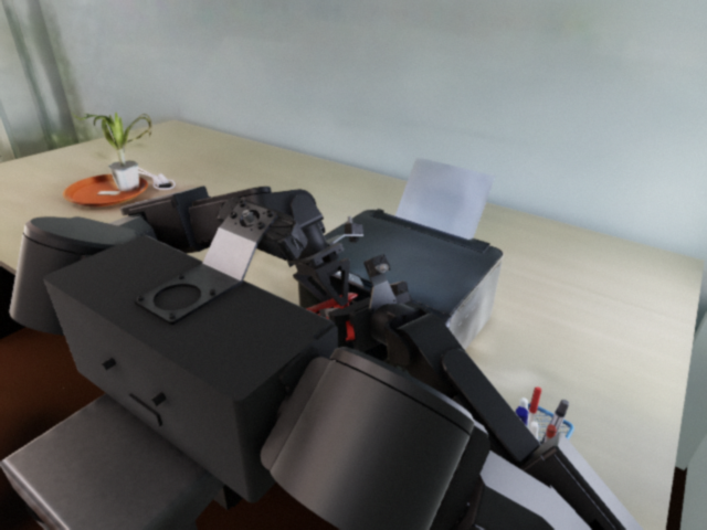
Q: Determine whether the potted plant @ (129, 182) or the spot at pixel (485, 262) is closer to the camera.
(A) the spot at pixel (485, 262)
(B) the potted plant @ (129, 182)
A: A
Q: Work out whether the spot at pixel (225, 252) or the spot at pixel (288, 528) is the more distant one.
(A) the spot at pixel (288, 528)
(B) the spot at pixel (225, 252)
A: A
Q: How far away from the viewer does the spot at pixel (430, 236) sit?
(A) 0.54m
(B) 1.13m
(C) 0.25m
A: B
